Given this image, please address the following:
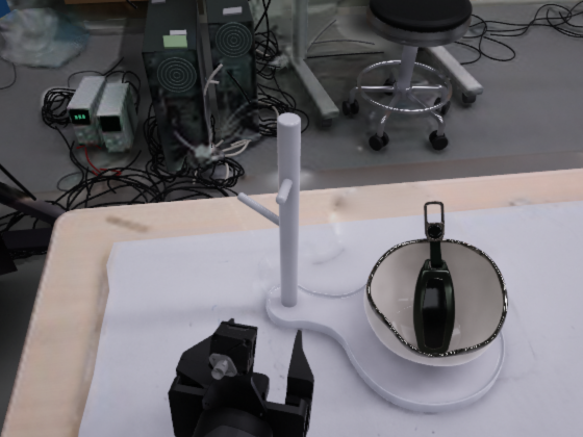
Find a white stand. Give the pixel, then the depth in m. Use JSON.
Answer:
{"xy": [376, 365], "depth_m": 0.546}

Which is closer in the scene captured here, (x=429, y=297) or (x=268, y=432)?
(x=268, y=432)

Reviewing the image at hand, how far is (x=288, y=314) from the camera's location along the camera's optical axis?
0.59 metres

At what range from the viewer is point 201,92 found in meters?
1.70

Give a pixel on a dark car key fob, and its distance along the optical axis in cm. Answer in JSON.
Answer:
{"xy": [436, 303], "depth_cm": 53.7}

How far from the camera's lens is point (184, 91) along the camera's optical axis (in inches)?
66.27

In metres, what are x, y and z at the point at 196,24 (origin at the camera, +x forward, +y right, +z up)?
(1.715, -0.306, 0.623)

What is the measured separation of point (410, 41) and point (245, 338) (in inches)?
58.56

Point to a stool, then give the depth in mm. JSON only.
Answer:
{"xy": [403, 4], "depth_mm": 1653}

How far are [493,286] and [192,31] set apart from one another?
140.7cm

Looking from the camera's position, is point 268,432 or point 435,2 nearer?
point 268,432

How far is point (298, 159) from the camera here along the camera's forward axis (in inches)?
17.74

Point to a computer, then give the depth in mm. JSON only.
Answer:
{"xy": [192, 128], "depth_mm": 1796}

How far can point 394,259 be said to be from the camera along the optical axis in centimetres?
57.2

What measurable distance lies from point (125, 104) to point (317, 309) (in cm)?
158.4

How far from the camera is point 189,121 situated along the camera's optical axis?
1.77 meters

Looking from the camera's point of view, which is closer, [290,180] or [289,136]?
[289,136]

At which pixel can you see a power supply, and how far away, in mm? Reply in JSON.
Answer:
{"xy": [111, 114], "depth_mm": 1869}

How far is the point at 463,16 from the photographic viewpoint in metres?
1.62

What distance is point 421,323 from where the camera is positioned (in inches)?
21.26

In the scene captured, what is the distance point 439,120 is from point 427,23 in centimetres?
43.9

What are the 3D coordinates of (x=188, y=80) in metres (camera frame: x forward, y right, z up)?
(1.663, -0.320, 0.430)
